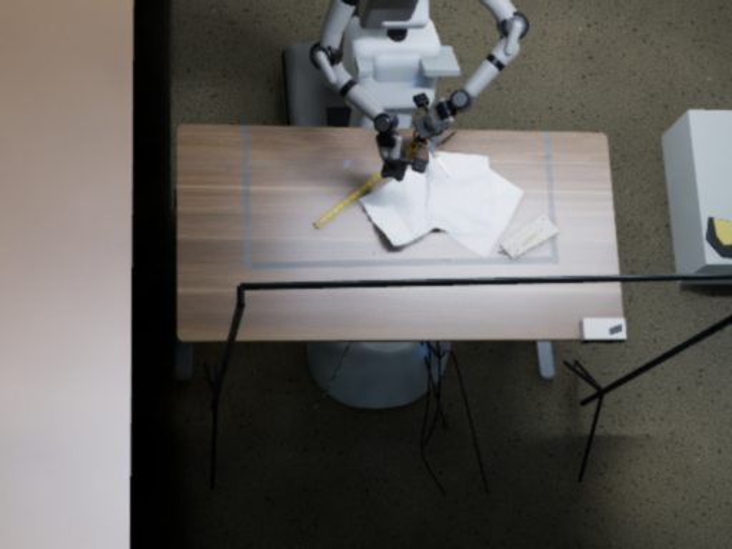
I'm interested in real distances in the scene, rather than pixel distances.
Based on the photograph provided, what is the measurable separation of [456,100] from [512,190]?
47.0 centimetres

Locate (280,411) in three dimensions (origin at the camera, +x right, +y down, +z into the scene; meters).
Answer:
(-0.320, 0.514, 5.110)

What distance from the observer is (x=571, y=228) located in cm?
455.9

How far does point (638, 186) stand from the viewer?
5.583 metres

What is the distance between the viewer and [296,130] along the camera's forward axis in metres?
4.499

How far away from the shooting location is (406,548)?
504.6 centimetres

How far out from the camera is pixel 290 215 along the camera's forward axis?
4419 mm

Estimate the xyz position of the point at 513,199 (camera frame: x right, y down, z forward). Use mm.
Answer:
(496, -251, 4548)

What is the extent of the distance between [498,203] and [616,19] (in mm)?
1626

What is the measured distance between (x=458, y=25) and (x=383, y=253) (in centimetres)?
159.3

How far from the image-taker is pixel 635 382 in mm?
5357

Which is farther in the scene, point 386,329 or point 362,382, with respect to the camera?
point 362,382

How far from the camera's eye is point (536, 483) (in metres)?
5.187

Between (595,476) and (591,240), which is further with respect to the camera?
(595,476)

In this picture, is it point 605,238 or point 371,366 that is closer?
point 605,238

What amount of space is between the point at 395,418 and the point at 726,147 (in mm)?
1688

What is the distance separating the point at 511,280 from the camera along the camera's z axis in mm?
3596
